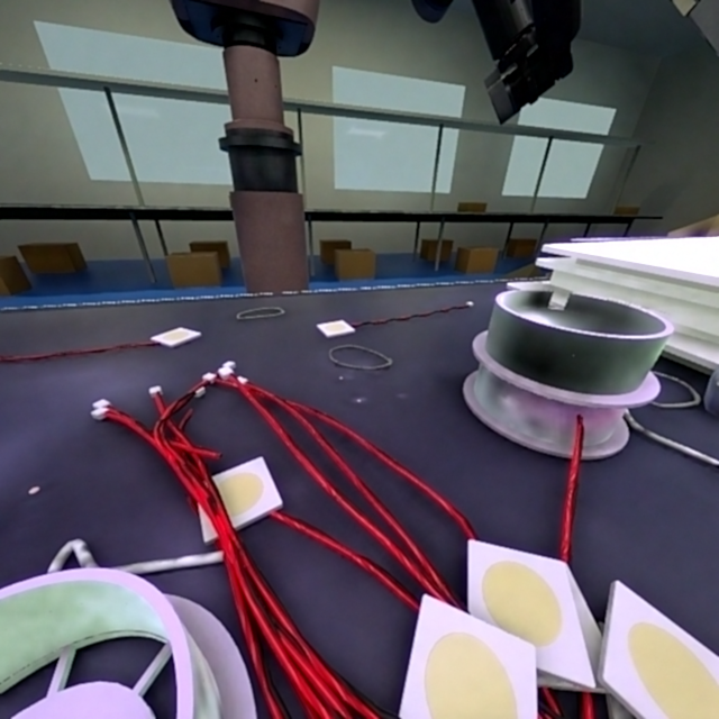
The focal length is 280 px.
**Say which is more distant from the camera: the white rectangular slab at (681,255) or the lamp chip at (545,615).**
white rectangular slab

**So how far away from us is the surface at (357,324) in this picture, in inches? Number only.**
7.4

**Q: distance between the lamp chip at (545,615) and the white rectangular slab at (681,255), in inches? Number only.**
9.2

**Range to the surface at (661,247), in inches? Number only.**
8.1

